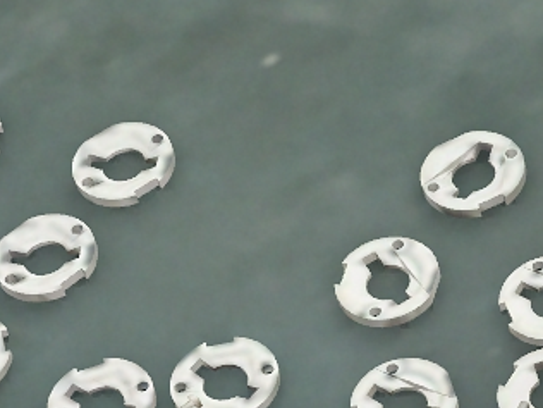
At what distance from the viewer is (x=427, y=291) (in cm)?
103.4

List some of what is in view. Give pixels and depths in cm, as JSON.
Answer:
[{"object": "white holder ring", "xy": [516, 405], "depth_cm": 100.6}]

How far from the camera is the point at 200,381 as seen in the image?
1.03 m

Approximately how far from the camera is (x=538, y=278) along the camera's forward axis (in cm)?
103.2

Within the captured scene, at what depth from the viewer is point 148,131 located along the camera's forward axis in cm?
108.6

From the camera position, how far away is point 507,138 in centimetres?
106.1

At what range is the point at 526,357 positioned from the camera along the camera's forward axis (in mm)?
1015

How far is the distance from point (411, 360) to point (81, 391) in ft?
0.26

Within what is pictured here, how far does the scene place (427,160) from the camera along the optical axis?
3.481 ft

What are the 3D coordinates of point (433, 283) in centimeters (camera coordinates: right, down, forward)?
(3.8, 1.8, 103.5)

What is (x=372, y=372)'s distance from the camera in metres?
1.02

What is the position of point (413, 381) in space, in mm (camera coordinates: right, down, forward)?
(32, 40, 1017)
